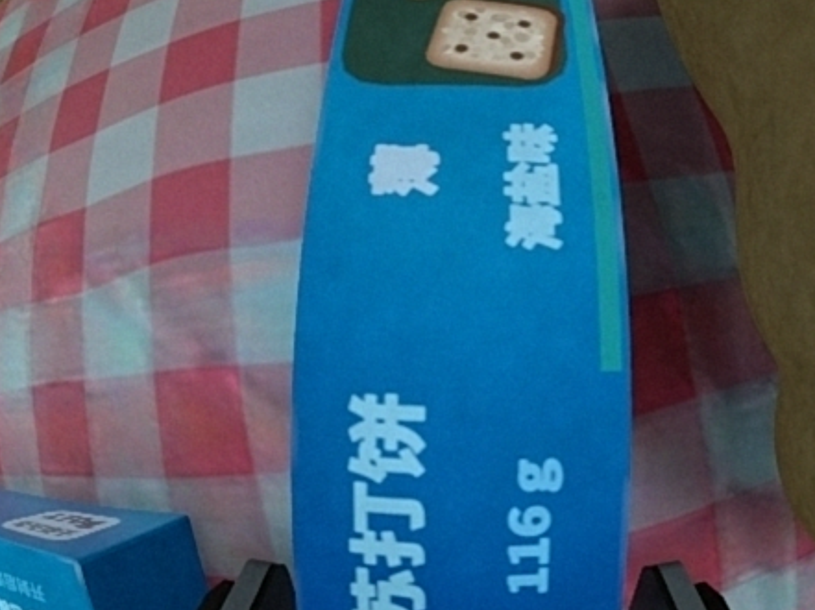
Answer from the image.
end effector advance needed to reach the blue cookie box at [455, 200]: 0.5 inches
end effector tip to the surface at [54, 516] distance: 4.6 inches
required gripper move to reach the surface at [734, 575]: 3.0 inches to the right, 1.0 inches down and 0.7 inches forward
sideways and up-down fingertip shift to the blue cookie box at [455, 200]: 0.0 inches to the left and 3.0 inches up
